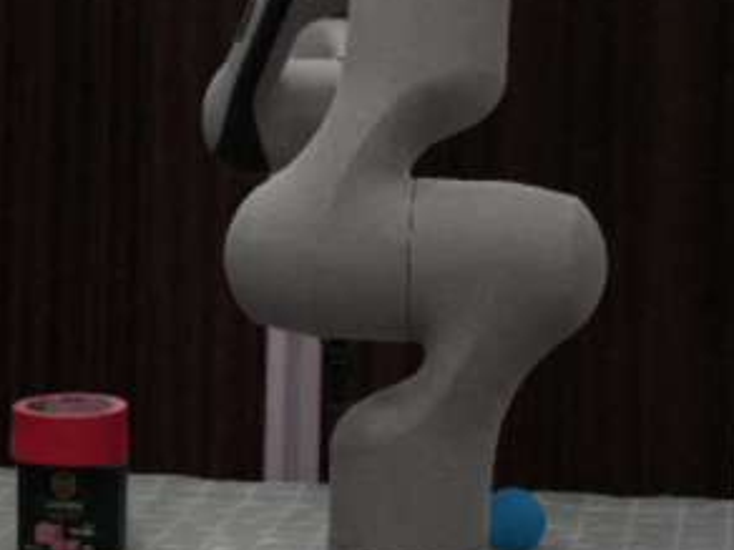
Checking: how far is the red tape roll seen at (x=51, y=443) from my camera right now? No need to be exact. 236 centimetres
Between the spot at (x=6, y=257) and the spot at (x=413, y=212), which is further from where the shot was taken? the spot at (x=6, y=257)
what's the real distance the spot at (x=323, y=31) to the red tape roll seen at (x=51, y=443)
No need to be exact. 43 centimetres
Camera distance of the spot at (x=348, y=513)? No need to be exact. 181 centimetres
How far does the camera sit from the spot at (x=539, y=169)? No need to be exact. 282 centimetres
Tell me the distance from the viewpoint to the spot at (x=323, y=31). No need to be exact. 235 centimetres
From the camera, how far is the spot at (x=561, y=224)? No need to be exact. 177 centimetres
